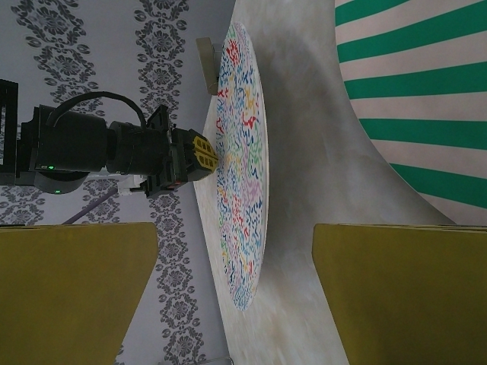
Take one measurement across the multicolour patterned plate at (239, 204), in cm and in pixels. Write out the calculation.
Physical size: about 20.6 cm
Opposite edges: (242, 22), (242, 311)
Size in pixels = 311 - 22 = 289 px
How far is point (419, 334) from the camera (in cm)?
3.4
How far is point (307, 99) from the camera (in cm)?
15.7
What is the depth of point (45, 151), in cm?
17.9
